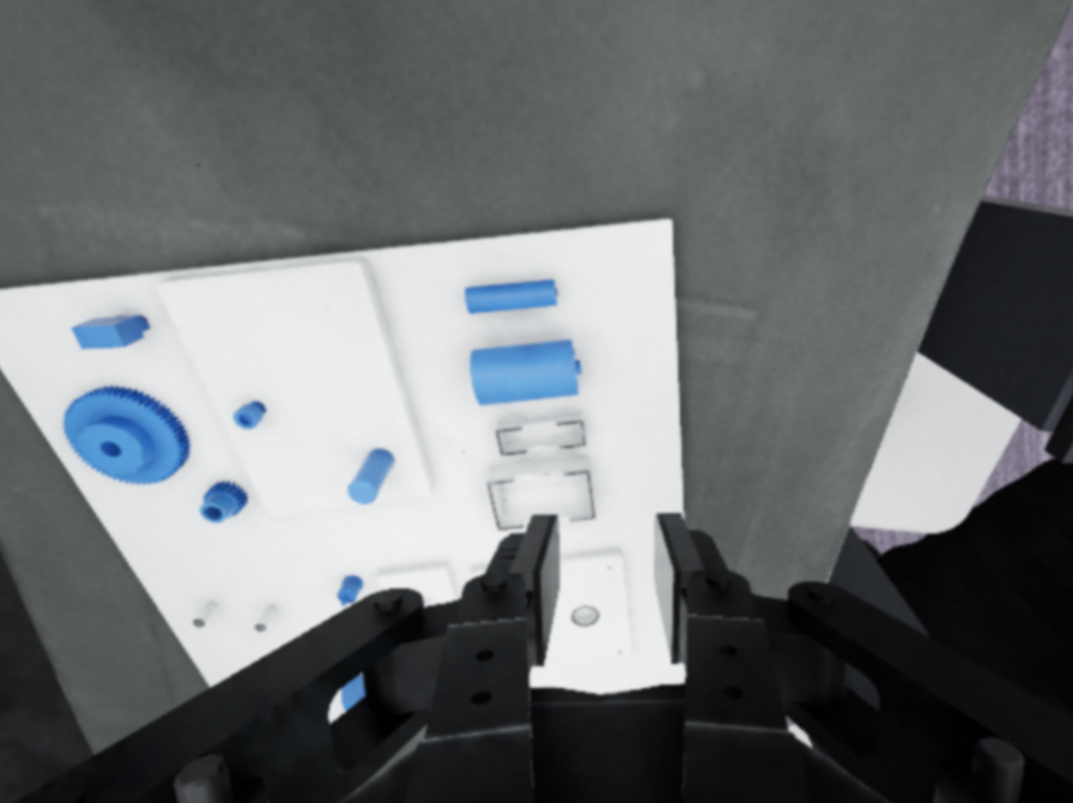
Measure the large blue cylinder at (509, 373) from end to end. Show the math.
Physical size ≈ 6.2 cm
Edges: (470, 378), (580, 366)
Apparent size = √((580 − 470)² + (378 − 366)²) = 111 px
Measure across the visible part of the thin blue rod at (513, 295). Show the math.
Physical size ≈ 5.1 cm
Edges: (465, 300), (557, 292)
Apparent size = √((557 − 465)² + (300 − 292)²) = 92 px
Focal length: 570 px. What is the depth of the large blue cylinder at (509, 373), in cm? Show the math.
Depth = focal length × physical size ÷ apparent size = 570 × 6.2 ÷ 111 = 31.8 cm
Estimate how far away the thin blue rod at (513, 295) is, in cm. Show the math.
Depth = focal length × physical size ÷ apparent size = 570 × 5.1 ÷ 92 = 31.6 cm
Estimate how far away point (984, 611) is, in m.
1.209
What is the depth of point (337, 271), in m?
0.299
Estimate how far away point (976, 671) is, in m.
0.084
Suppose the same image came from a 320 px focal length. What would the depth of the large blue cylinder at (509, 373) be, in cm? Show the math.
Depth = focal length × physical size ÷ apparent size = 320 × 6.2 ÷ 111 = 17.9 cm
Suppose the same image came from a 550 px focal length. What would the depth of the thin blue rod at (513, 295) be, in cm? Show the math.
Depth = focal length × physical size ÷ apparent size = 550 × 5.1 ÷ 92 = 30.5 cm
